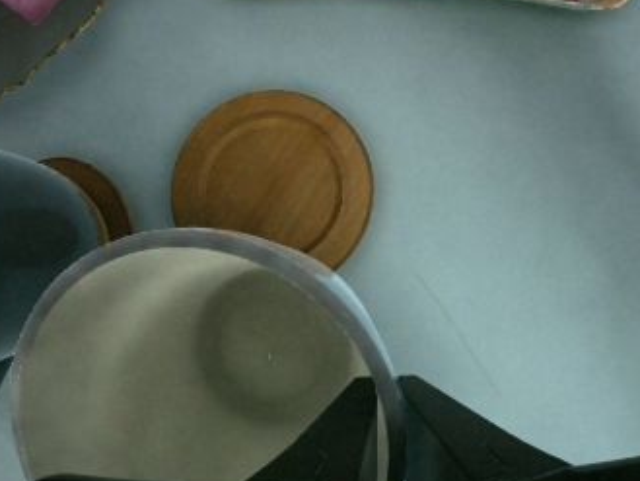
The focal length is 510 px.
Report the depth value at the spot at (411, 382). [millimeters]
98 mm
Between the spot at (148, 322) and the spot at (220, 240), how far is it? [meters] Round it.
0.08 m
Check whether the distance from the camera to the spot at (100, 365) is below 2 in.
Nope
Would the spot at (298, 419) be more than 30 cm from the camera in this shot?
Nope
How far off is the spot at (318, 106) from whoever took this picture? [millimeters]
218 mm
